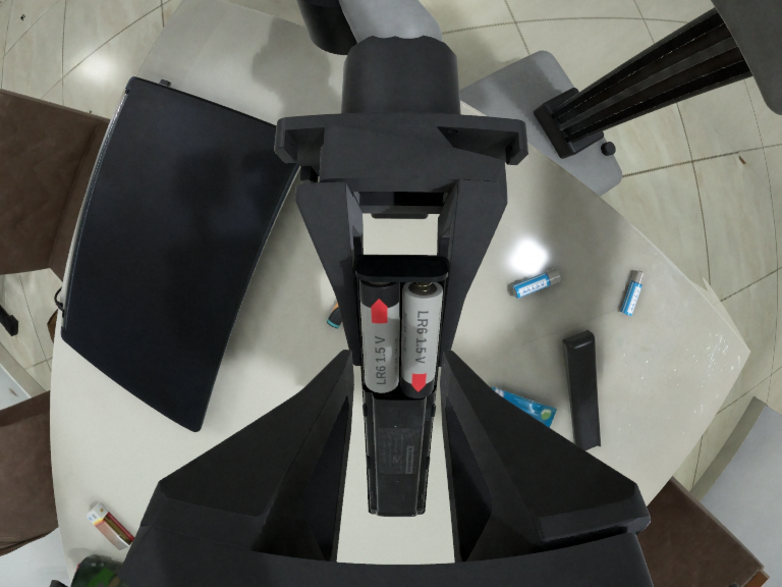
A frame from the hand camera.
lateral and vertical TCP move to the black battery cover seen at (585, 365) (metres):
0.203 to the right, 0.162 down
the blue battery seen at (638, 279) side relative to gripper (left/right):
right
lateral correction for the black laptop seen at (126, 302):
left
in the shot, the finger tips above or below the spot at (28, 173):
below
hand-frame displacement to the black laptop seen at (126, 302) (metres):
0.294 to the left, 0.095 down, 0.186 forward
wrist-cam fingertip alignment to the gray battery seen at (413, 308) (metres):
0.006 to the right, 0.011 up
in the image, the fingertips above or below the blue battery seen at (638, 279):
below
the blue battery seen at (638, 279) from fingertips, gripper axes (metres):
0.262 to the right, 0.076 down, 0.208 forward
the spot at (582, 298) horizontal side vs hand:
right
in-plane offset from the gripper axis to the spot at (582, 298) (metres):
0.197 to the right, 0.102 down
